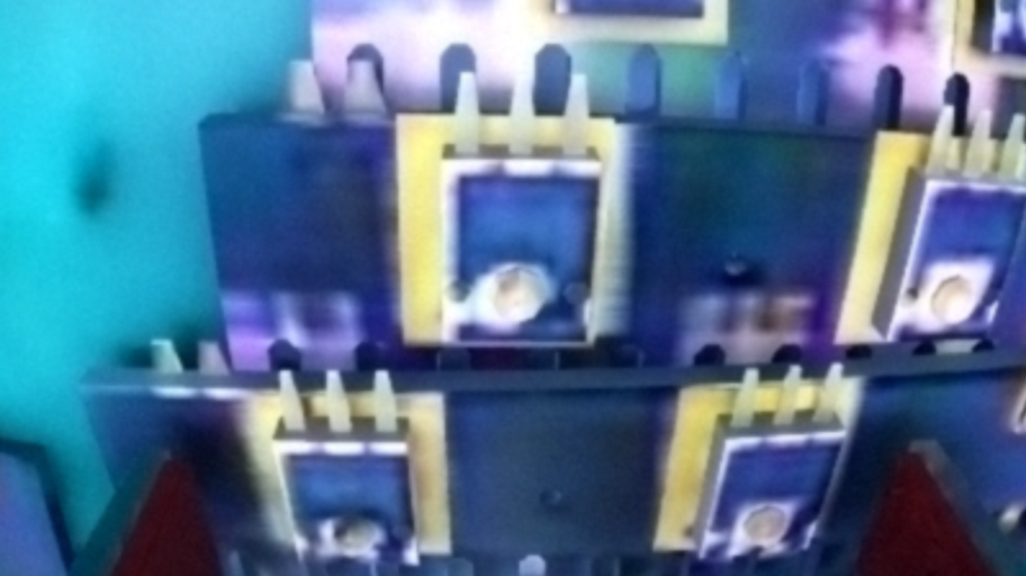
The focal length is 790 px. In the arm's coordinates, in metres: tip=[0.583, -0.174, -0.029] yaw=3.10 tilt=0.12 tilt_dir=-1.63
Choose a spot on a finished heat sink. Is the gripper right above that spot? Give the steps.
Finished heat sink: at (855, 268)
Going straight down, the gripper lands at: (544, 489)
Gap right in the image ≈ 0.037 m
Gap up in the image ≈ 0.031 m
Image right, in the arm's axes = (cos(yaw), sin(yaw)) = (cos(3.10), sin(3.10)) = (-0.999, 0.042)
Image up, in the arm's axes = (-sin(yaw), cos(yaw)) = (-0.042, -0.999)
Move = gap right × image right + gap up × image up = 0.037 × (-0.999, 0.042) + 0.031 × (-0.042, -0.999) = (-0.038, -0.029) m
Goal = tip + move = (0.583, -0.174) + (-0.038, -0.029) = (0.545, -0.203) m
Distance to move = √((-0.038)² + (-0.029)²) = 0.048 m
Lined up (within 0.02 m)? 0.048 ≥ 0.02, so no
